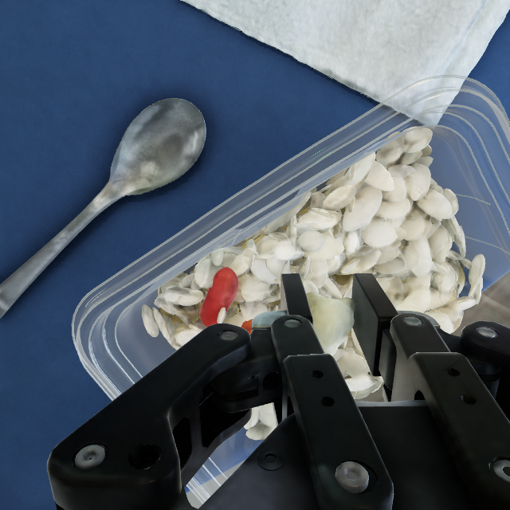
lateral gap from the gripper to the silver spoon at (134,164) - left 0.087 m
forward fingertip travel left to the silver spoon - 0.066 m
